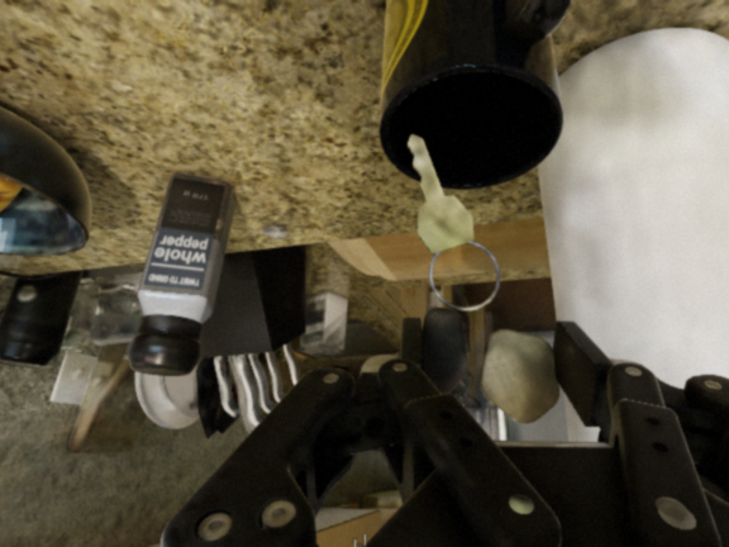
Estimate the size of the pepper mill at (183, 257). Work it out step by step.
Physical size ≈ 12.8 cm
Opposite edges: (172, 315), (201, 177)
Apparent size = √((201 - 172)² + (315 - 177)²) = 141 px
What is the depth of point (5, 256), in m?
0.573
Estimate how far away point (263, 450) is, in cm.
8.7
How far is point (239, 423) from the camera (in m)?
1.505
